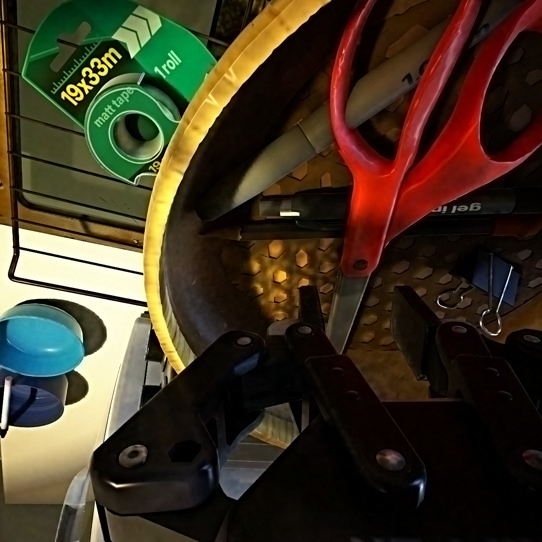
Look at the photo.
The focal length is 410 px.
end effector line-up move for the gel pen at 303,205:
Left: 0.8 inches and up: 1.6 inches.
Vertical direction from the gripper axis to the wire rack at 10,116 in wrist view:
Up.
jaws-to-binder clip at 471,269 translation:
Right: 2.8 inches, up: 0.0 inches and forward: 1.8 inches.
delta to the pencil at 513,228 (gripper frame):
Right: 3.0 inches, up: 1.0 inches and forward: 1.1 inches.
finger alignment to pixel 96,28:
Left: 5.1 inches and up: 4.8 inches.
